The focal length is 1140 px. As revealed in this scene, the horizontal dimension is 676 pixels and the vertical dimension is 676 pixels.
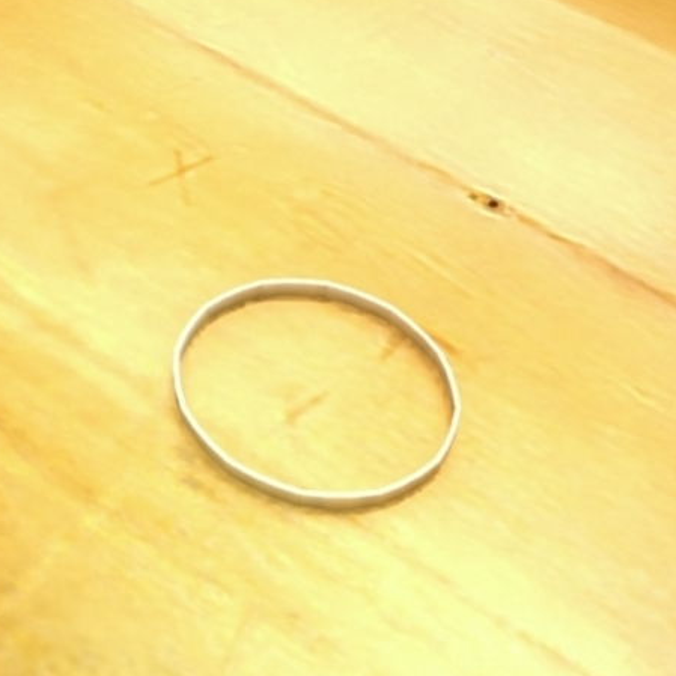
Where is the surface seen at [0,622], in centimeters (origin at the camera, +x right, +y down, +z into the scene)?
(-5.0, 4.2, 17.2)

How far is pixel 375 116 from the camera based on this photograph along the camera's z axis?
255mm

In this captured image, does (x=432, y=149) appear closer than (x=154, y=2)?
Yes

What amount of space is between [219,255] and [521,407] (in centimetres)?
6.6

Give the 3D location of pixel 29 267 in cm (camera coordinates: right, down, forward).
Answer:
(-5.9, -1.4, 21.9)

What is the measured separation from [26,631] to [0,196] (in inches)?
3.82

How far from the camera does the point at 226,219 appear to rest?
0.757ft

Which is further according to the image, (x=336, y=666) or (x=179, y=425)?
(x=179, y=425)

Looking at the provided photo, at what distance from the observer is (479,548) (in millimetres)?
183

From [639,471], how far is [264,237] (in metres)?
0.086

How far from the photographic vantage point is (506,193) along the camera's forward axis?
0.240 meters

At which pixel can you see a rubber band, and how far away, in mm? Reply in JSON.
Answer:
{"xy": [225, 462], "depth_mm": 187}

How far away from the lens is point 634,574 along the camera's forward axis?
7.14 inches

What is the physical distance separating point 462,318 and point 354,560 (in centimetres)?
5.6

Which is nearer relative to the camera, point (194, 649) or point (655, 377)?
point (194, 649)

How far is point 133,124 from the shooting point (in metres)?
0.249

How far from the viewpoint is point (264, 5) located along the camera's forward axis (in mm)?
282

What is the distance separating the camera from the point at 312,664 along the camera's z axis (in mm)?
169
